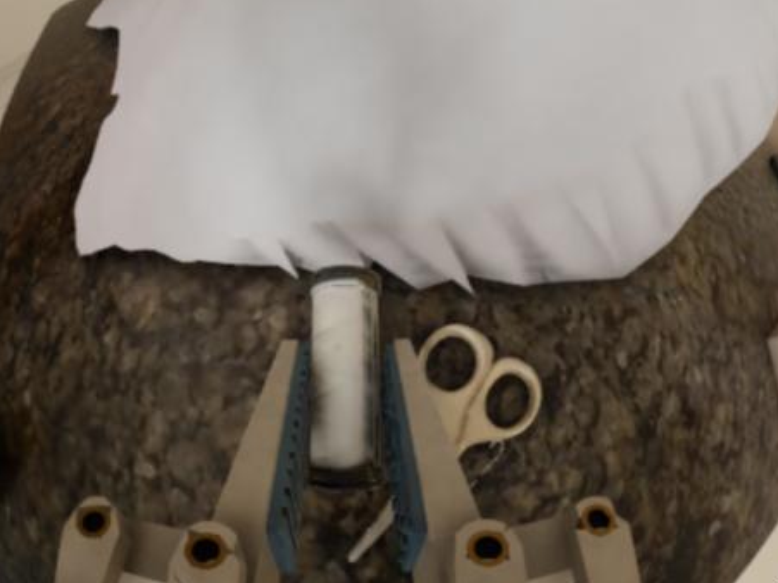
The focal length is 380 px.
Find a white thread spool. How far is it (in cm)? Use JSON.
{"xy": [333, 438], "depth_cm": 8.5}
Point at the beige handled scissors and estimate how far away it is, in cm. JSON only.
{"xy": [461, 423], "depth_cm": 13.2}
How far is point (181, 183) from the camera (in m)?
0.143
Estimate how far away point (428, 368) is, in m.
0.146
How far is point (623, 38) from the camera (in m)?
0.087
